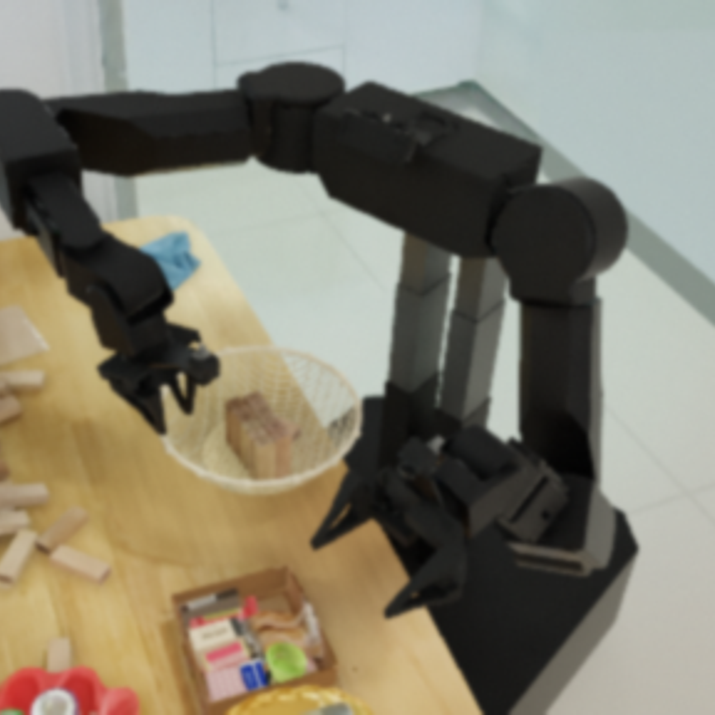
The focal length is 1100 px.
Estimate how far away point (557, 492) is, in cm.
117.5
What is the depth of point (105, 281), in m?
1.114
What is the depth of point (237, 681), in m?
1.076
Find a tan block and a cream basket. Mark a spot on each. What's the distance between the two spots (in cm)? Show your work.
Tan block: pixel (88, 567), depth ≈ 119.4 cm
Cream basket: pixel (219, 455), depth ≈ 134.7 cm
Gap in the image plane ≈ 16.8 cm
Depth gap = 134.7 − 119.4 = 15.3 cm
Straight-line distance = √(gap in the image plane² + depth gap²) = √(16.8² + 15.3²) = 22.7 cm
